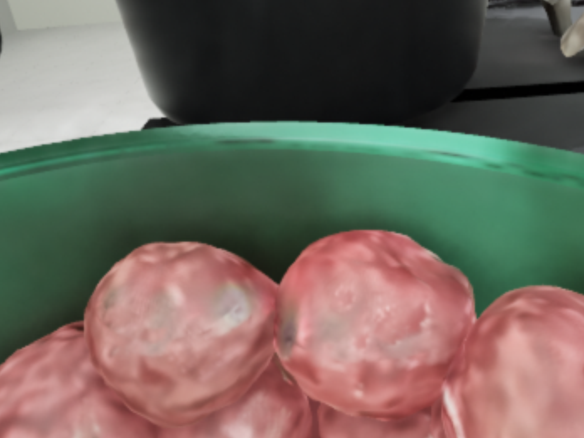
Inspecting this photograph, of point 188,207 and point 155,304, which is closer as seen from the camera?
point 155,304

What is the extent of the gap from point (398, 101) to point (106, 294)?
0.477m

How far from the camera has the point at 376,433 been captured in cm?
17.6

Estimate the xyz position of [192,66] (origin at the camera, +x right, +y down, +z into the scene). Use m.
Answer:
(-0.105, -0.159, 0.585)

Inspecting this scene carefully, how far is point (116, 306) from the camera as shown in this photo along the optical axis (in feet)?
0.559

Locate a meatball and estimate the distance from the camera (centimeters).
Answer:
(208,341), 16.7 centimeters

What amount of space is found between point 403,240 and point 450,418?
6.2 centimetres

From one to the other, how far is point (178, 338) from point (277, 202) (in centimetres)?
7.1

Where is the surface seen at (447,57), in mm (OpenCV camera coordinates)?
(166, -173, 604)

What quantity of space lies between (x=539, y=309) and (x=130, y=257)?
0.124 meters

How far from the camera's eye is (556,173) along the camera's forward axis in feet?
0.580

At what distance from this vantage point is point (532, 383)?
0.135 meters

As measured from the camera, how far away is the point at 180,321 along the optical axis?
0.544 feet

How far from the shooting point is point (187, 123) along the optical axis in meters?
0.650

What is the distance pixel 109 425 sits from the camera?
17.6 cm

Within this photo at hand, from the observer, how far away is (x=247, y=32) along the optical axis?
53.7cm

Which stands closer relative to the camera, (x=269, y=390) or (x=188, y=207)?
(x=269, y=390)

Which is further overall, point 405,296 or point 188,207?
point 188,207
